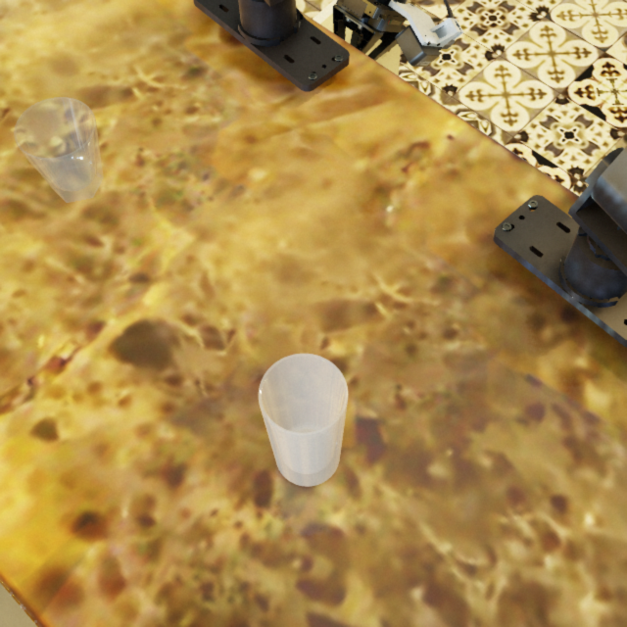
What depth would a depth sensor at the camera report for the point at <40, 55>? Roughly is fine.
Looks like 1.01 m.
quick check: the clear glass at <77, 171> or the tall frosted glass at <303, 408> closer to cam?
Should be the tall frosted glass.
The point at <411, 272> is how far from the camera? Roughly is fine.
It's roughly 0.86 m from the lens.
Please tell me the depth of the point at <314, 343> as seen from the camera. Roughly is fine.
Roughly 0.82 m from the viewpoint.
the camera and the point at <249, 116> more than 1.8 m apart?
No
